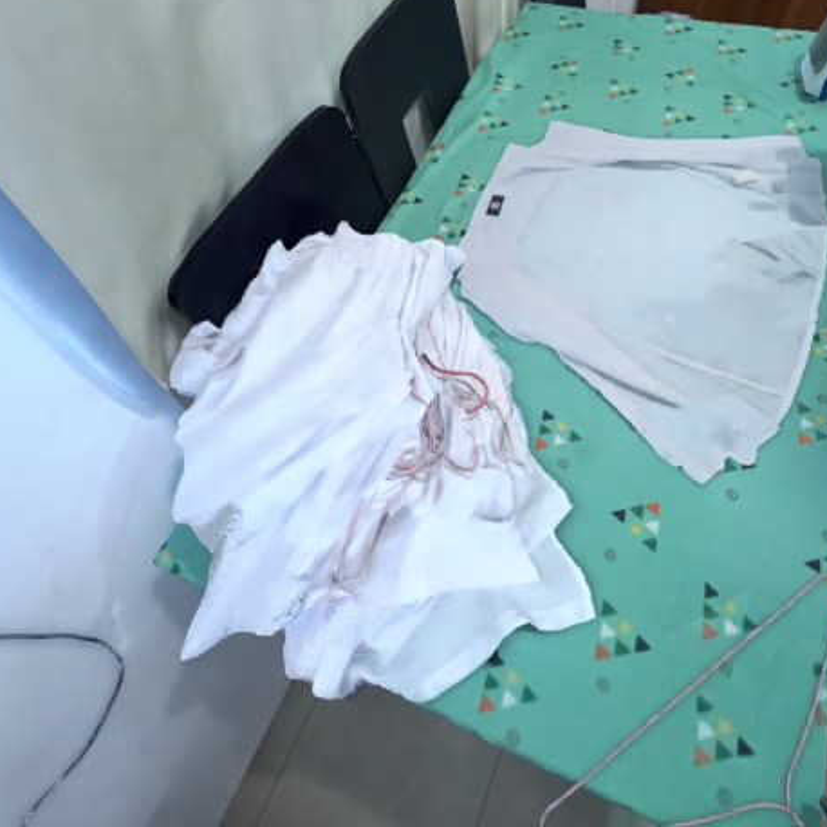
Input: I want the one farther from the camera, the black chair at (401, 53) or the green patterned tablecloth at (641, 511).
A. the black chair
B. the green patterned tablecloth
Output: A
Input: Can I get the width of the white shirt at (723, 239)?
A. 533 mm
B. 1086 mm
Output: A
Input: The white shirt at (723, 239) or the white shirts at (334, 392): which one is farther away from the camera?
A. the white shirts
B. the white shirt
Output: B
